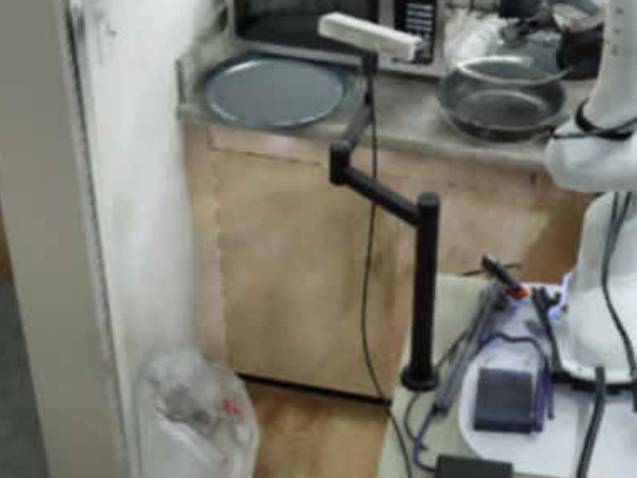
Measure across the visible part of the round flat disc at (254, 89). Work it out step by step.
Real span ~ 31.3 cm
Edge pixels: (201, 82), (346, 102)
Apparent span = sqrt((346 - 201)**2 + (102 - 82)**2) = 146 px
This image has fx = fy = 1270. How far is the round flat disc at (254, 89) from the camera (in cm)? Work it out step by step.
Depth = focal length * real span / apparent span = 1270 * 31.3 / 146 = 272.3 cm
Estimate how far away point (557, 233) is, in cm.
265.5
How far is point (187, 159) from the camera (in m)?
2.737
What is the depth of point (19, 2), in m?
2.041
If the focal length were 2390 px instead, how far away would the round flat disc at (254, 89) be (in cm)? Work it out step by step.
Depth = focal length * real span / apparent span = 2390 * 31.3 / 146 = 512.4 cm
